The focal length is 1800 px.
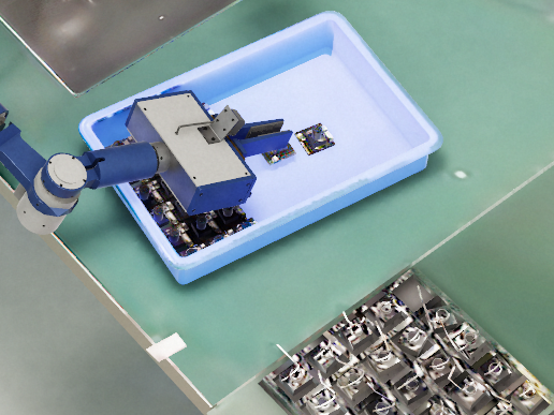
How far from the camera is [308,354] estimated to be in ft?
6.790

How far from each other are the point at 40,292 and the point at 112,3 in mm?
768

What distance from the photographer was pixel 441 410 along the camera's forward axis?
6.616 feet

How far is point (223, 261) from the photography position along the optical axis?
2.127m

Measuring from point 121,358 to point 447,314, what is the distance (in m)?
0.956

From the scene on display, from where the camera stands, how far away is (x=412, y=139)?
7.337ft

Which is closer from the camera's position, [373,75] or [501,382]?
[501,382]

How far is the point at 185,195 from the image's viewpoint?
2072mm

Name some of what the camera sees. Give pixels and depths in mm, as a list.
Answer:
- grey base plate [89,45]: 2327 mm

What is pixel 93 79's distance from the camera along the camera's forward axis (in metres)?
2.294

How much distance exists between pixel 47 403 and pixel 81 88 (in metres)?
0.759

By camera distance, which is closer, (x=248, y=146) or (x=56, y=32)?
(x=248, y=146)

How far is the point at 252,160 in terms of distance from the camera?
223.0 cm

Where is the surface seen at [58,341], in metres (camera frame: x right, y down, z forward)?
(-0.356, 0.219, 2.941)

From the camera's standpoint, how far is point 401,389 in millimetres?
2038

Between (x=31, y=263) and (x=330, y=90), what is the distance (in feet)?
2.969

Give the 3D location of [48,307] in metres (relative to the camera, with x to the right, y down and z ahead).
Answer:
(-0.377, 0.165, 2.978)
